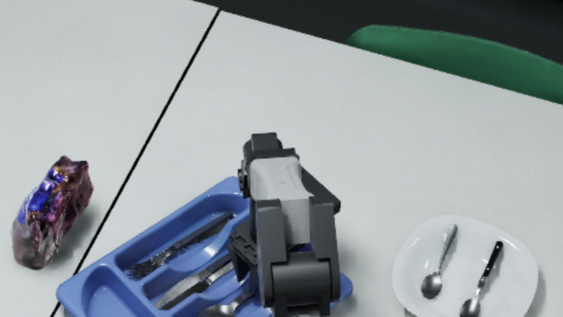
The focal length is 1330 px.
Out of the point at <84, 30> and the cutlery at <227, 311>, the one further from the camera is the point at <84, 30>.
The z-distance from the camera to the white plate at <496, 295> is 201 centimeters.
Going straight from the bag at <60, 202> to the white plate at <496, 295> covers 67 centimeters.
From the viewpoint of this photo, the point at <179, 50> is 232 centimeters away.
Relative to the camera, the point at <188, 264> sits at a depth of 202 centimeters.
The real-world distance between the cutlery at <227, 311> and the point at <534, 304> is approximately 47 centimeters.
